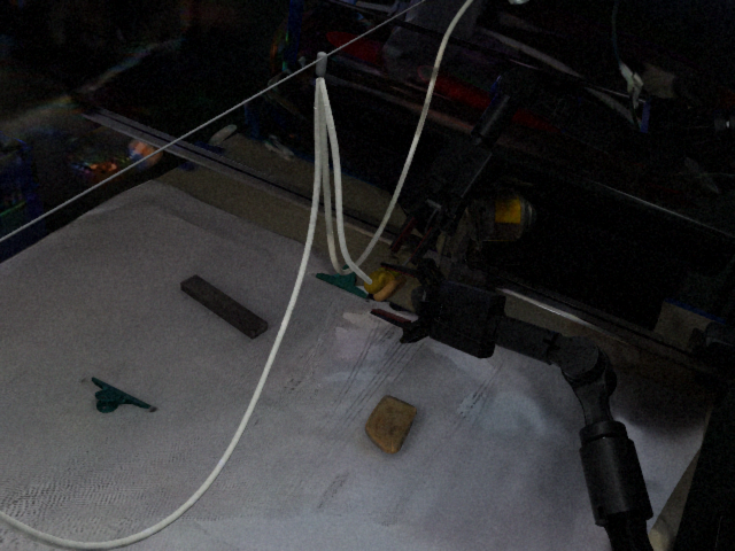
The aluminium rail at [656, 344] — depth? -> I'd say 6 ft.
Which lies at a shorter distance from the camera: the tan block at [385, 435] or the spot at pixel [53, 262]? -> The tan block at [385, 435] is closer.
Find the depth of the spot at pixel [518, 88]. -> 4 ft.
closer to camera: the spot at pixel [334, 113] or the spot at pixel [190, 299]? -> The spot at pixel [190, 299], I think.
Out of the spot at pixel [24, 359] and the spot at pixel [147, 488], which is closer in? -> The spot at pixel [147, 488] is closest.
